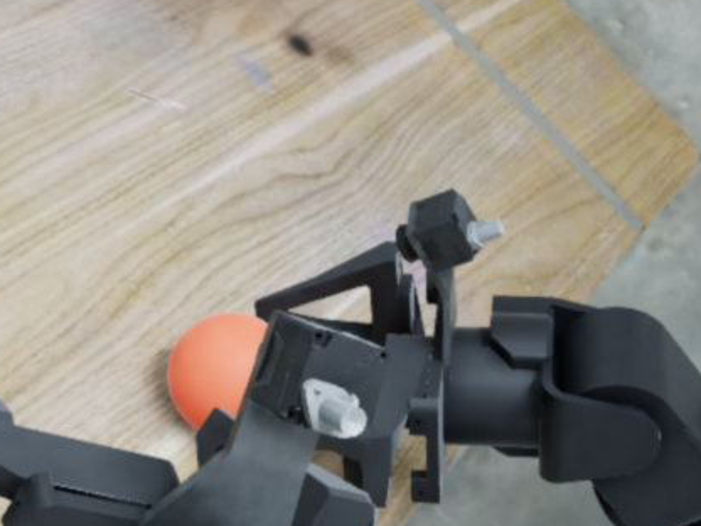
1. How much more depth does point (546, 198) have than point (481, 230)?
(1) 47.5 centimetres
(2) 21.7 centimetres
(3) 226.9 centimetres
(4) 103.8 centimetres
(1) 47.5 centimetres
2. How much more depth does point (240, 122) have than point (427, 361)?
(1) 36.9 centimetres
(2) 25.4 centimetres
(2) 25.4 centimetres
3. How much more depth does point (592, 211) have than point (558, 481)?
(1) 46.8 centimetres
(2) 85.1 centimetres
(1) 46.8 centimetres
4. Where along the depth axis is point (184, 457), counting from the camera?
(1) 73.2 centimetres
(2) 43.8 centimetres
(1) 73.2 centimetres
